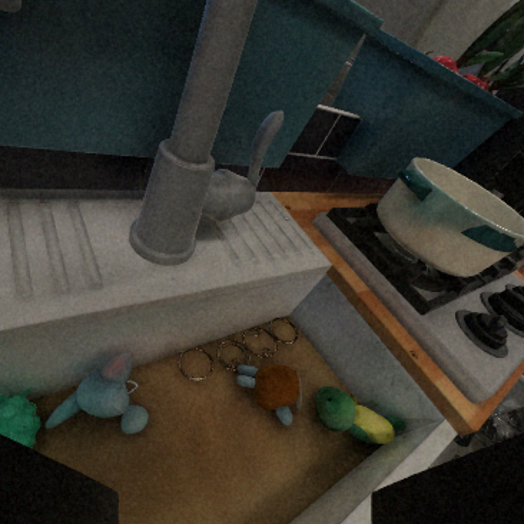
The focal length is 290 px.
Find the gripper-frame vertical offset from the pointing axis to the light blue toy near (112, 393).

down 3.0 cm

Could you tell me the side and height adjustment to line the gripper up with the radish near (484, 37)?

right 24.5 cm, then up 28.5 cm

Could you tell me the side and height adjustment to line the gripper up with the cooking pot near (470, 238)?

right 19.9 cm, then up 8.6 cm

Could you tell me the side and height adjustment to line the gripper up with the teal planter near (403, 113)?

right 16.6 cm, then up 21.2 cm

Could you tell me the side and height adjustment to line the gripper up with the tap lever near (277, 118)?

right 2.7 cm, then up 15.2 cm

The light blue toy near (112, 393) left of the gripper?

yes

